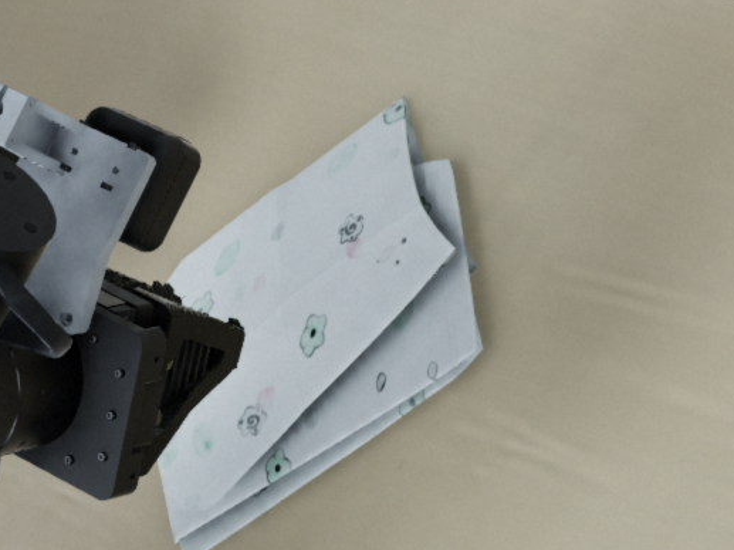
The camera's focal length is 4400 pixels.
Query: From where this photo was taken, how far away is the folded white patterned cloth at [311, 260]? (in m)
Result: approx. 1.90 metres
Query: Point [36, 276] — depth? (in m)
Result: approx. 1.55 metres
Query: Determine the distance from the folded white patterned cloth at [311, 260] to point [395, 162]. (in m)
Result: approx. 0.06 metres
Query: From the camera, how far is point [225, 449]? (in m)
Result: approx. 1.91 metres
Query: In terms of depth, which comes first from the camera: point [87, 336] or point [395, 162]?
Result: point [87, 336]
